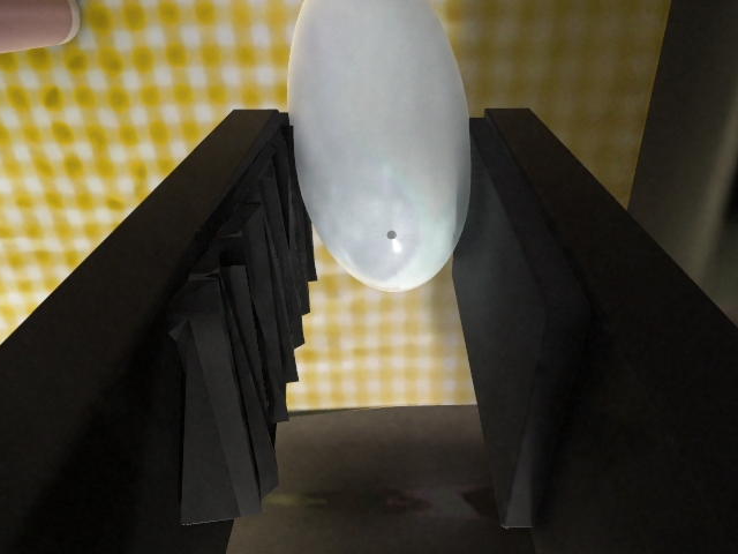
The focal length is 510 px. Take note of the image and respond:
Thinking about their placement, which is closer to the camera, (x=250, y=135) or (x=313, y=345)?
(x=250, y=135)

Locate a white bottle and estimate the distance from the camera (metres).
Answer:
[379,64], 0.057 metres

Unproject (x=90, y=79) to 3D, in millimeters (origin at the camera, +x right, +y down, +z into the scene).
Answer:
(-154, -110, 290)

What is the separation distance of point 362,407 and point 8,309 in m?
0.258

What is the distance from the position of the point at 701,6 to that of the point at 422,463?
2.794ft

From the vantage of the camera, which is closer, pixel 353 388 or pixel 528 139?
pixel 528 139

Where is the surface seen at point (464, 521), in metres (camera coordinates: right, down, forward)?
(0.205, 0.522, 1.088)

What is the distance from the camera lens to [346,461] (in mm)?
1015

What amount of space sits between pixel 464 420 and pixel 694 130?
61.7 cm

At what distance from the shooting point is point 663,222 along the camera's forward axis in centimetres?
62.5

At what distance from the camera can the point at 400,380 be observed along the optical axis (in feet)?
1.249

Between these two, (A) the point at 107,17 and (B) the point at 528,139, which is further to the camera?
(A) the point at 107,17

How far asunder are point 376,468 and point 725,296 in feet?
2.356

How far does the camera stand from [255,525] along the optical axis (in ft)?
3.649

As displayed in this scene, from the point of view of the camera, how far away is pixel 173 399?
37mm

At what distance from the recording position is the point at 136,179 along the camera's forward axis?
31.6 centimetres

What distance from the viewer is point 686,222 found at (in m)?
0.575

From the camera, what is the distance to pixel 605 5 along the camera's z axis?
10.33 inches
